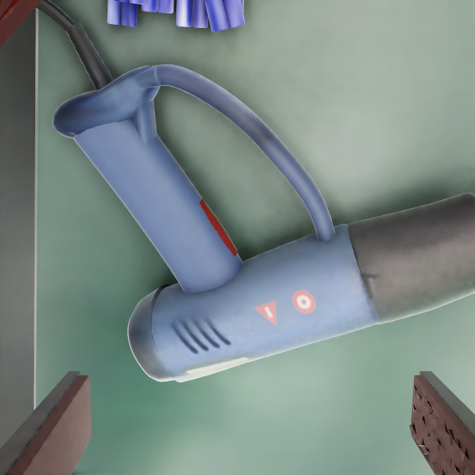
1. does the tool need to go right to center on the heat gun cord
No.
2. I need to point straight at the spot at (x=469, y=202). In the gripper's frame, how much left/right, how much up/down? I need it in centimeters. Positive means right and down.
[12.0, -4.8]
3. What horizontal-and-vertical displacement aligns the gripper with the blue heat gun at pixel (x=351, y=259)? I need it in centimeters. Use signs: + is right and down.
[5.8, -1.7]
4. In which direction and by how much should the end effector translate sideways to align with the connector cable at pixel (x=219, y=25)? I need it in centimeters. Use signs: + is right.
-1.3
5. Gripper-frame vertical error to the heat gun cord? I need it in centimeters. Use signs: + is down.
-14.7
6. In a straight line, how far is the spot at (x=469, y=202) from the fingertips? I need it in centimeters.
19.3
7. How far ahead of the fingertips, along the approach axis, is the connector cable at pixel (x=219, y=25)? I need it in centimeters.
15.9
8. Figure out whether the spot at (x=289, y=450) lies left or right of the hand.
right
